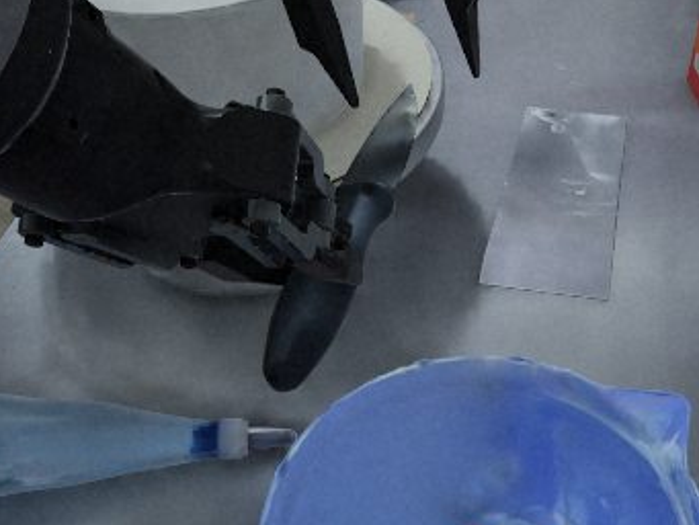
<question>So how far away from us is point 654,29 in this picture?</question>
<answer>88.4 cm.</answer>
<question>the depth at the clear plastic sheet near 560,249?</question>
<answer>67.1 cm.</answer>
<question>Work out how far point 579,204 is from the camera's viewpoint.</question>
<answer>70.5 cm.</answer>
